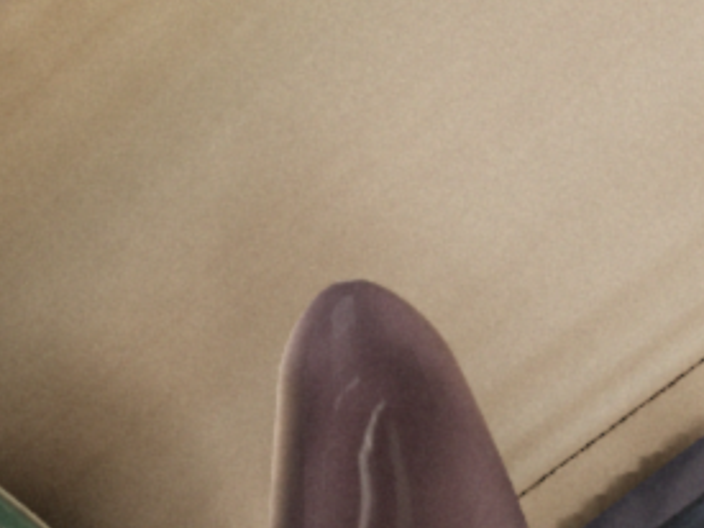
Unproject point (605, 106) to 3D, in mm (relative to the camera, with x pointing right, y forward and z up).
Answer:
(48, 228, 30)

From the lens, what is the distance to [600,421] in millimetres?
243

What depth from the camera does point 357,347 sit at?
0.130 m

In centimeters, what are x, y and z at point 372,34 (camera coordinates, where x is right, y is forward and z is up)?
(0.4, 22.8, 4.3)

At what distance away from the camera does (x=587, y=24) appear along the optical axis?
225 millimetres

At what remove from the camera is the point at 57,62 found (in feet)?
0.767

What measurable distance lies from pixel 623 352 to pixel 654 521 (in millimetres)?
35

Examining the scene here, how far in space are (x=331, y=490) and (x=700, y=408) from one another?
5.29 inches

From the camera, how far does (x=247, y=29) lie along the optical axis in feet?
0.754

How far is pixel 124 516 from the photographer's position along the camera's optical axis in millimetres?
255

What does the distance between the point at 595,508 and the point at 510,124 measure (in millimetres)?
83

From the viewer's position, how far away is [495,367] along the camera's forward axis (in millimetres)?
242

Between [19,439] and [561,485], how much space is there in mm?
113

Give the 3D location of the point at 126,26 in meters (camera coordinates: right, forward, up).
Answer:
(-0.042, 0.231, 0.044)

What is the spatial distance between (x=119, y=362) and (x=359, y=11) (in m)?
0.085

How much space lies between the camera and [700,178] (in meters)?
0.230

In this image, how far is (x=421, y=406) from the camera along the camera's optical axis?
130 mm
